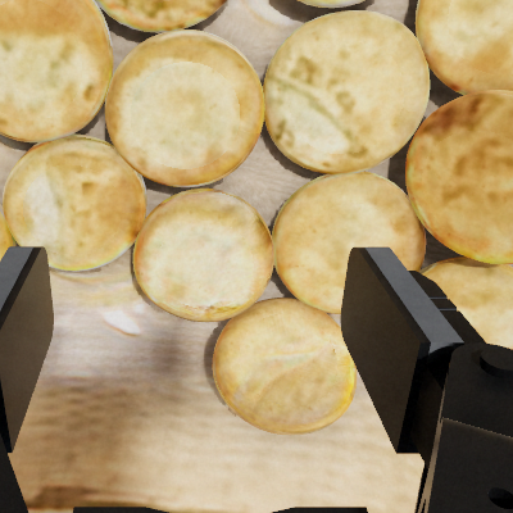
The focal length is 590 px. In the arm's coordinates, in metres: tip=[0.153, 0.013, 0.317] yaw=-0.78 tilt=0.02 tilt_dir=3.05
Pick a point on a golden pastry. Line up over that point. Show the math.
Golden pastry: at (498, 169)
Going straight down, the gripper lands at: (189, 79)
Error right in the picture ≈ 0.166 m
Error up in the picture ≈ -0.040 m
Picture right, in the arm's axes = (cos(yaw), sin(yaw)) = (cos(-0.78), sin(-0.78)) = (0.711, -0.703)
Picture up, in the arm's axes = (-sin(yaw), cos(yaw)) = (0.703, 0.711)
Move = error right × picture right + error up × picture up = 0.166 × (0.711, -0.703) + (-0.040) × (0.703, 0.711) = (0.090, -0.145) m
New position = tip + move = (0.153, 0.013) + (0.090, -0.145) = (0.243, -0.132) m
Distance to move = √(0.090² + (-0.145)²) = 0.171 m
Lined up to begin with (within 0.02 m)? 0.171 ≥ 0.02, so no
